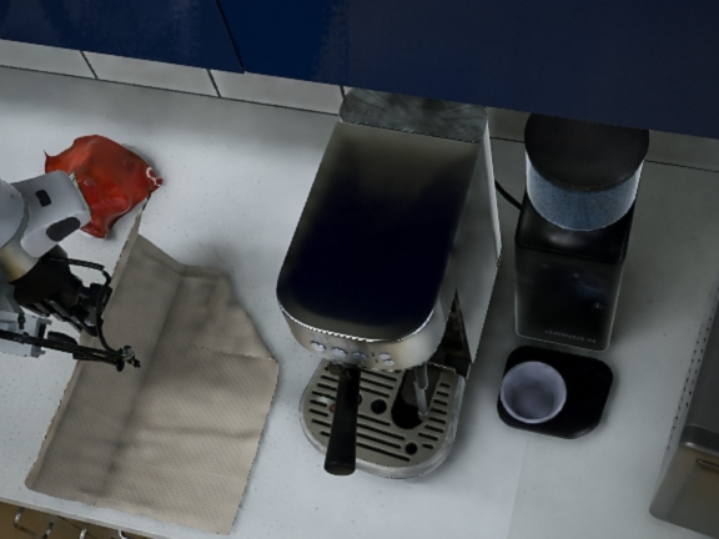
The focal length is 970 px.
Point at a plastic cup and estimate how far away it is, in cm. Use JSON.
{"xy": [528, 398], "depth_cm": 116.1}
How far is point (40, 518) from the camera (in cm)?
150.3
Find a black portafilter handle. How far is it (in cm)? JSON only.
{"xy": [340, 436], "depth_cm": 95.9}
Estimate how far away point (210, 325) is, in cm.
125.7
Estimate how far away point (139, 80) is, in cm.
145.3
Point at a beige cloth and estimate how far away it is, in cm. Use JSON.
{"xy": [122, 446], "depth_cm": 119.1}
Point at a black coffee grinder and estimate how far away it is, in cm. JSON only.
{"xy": [557, 291], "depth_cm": 108.2}
